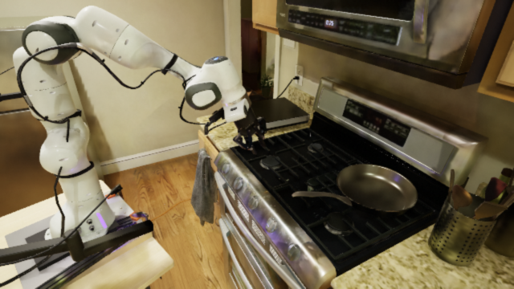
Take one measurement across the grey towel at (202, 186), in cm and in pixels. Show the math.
True size ≈ 14.4 cm
Edge pixels: (193, 185), (217, 189)
Size in pixels = √((217 − 193)² + (189 − 185)²) = 24 px
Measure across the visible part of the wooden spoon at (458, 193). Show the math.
True size ≈ 6.1 cm
Edge pixels: (455, 184), (464, 207)
Size in pixels = √((464 − 455)² + (207 − 184)²) = 25 px
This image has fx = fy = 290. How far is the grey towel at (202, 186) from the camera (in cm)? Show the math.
Distance from the camera = focal length × true size ÷ size in pixels = 290 × 14.4 ÷ 24 = 174.0 cm
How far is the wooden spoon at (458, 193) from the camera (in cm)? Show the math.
Distance from the camera = focal length × true size ÷ size in pixels = 290 × 6.1 ÷ 25 = 70.8 cm
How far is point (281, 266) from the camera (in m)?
0.889
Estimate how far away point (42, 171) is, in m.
1.912
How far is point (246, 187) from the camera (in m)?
1.111
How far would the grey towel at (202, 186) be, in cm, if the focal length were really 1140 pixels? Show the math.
Distance from the camera = focal length × true size ÷ size in pixels = 1140 × 14.4 ÷ 24 = 684.0 cm
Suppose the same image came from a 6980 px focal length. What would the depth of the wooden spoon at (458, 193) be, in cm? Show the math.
Distance from the camera = focal length × true size ÷ size in pixels = 6980 × 6.1 ÷ 25 = 1703.1 cm
